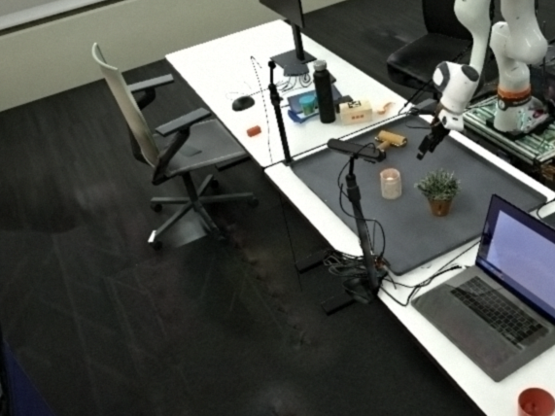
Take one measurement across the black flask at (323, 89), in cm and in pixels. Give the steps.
Actual size ~ 23.4 cm
Opposite edges: (320, 70), (329, 123)
Size in the image = sqrt((329 - 320)**2 + (123 - 70)**2) = 54 px
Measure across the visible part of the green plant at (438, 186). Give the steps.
Actual size ~ 13.4 cm
Opposite edges: (429, 172), (451, 205)
Size in the image = sqrt((451 - 429)**2 + (205 - 172)**2) = 40 px
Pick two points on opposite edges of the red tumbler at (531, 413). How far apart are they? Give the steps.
Actual size ~ 8.0 cm
Opposite edges: (517, 413), (554, 413)
Size in the image = 554 - 517 = 37 px
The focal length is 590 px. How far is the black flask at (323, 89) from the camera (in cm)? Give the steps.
Distance = focal length * actual size / size in the image = 590 * 23.4 / 54 = 255.7 cm
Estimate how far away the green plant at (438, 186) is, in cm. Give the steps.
Distance = focal length * actual size / size in the image = 590 * 13.4 / 40 = 197.7 cm
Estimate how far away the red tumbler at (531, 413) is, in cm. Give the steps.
Distance = focal length * actual size / size in the image = 590 * 8.0 / 37 = 127.6 cm
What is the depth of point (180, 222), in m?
3.484
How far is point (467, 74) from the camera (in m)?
1.877
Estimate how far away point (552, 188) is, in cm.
327.4
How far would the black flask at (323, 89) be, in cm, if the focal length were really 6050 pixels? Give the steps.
Distance = focal length * actual size / size in the image = 6050 * 23.4 / 54 = 2621.7 cm
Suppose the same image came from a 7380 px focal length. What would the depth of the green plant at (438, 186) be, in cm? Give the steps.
Distance = focal length * actual size / size in the image = 7380 * 13.4 / 40 = 2472.3 cm
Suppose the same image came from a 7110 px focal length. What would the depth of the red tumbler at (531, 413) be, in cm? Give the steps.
Distance = focal length * actual size / size in the image = 7110 * 8.0 / 37 = 1537.3 cm
